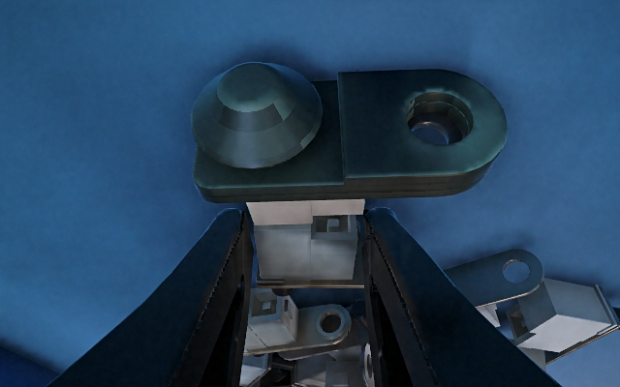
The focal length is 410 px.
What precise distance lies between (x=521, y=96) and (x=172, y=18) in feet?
0.19

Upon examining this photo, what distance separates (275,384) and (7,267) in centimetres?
9.6

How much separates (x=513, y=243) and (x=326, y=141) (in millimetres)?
68

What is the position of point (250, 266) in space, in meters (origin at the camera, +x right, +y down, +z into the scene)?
(-0.013, 0.016, 0.088)

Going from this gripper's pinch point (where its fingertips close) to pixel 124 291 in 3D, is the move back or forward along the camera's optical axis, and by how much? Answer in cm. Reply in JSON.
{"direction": "forward", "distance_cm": 3.3}

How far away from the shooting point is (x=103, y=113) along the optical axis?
0.07m

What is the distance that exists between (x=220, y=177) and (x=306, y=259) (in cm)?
3.5

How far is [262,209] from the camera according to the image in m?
0.07

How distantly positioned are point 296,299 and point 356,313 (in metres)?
0.02

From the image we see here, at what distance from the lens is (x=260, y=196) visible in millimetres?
61

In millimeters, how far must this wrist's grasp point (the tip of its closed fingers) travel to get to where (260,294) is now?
39

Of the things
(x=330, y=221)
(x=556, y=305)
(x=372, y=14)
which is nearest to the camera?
(x=372, y=14)

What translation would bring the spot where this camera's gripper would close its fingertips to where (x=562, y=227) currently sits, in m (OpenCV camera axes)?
(0.062, 0.001, 0.011)

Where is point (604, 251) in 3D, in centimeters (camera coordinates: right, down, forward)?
(7.6, 1.5, 10.8)

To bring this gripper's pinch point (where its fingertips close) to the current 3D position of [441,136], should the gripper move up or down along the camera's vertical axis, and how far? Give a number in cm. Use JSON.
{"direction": "up", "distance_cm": 1.8}

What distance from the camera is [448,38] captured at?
2.53 inches

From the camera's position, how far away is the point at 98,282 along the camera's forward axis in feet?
0.39

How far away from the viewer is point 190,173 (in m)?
0.09

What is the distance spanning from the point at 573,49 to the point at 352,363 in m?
0.10

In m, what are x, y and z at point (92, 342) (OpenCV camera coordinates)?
(-0.079, 0.054, 0.150)

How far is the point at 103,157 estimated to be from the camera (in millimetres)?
83

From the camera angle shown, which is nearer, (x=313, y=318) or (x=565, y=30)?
(x=565, y=30)

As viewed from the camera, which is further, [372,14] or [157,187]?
[157,187]

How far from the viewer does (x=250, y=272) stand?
8.8 cm

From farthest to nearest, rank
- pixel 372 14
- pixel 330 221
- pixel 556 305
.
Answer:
pixel 556 305 > pixel 330 221 > pixel 372 14

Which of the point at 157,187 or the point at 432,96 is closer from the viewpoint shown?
the point at 432,96

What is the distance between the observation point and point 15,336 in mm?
146
